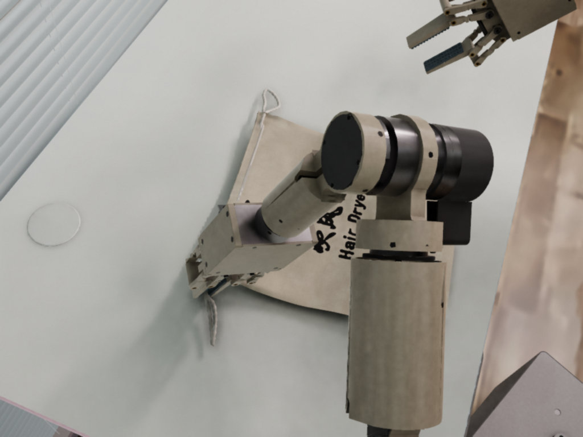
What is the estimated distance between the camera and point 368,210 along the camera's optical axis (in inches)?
30.12

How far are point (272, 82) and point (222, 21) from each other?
15.0 cm

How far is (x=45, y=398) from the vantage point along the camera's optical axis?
2.028ft

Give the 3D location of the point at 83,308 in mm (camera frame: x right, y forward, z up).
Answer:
(-234, 675, -101)

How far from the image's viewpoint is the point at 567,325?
5.216 feet

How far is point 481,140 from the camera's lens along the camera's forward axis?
0.44 metres

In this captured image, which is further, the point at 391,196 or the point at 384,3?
the point at 384,3

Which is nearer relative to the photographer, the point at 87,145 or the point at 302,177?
the point at 302,177

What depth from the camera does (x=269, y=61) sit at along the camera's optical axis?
0.91 m

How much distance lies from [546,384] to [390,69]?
70.3 centimetres

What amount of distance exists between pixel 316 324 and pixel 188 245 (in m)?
0.18

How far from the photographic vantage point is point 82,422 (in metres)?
0.61

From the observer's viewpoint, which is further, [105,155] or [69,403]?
[105,155]

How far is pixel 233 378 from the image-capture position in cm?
64.8

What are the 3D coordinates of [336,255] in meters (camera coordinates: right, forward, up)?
(0.054, 0.726, -0.045)

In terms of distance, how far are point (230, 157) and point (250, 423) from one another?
351 mm

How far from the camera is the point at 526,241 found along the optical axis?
5.641 ft
